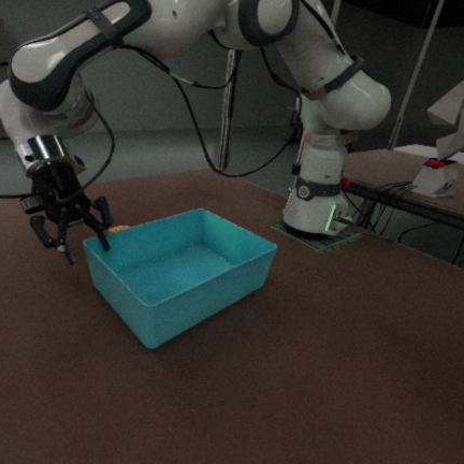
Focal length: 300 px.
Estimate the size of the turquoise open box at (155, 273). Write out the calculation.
Actual size ≈ 33.4 cm
Endpoints: (107, 301), (239, 225)
Apparent size = sqrt((239 - 107)^2 + (301 - 225)^2) = 152 px
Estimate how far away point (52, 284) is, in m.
0.62
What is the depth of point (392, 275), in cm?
72.7
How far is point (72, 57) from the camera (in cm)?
45.3
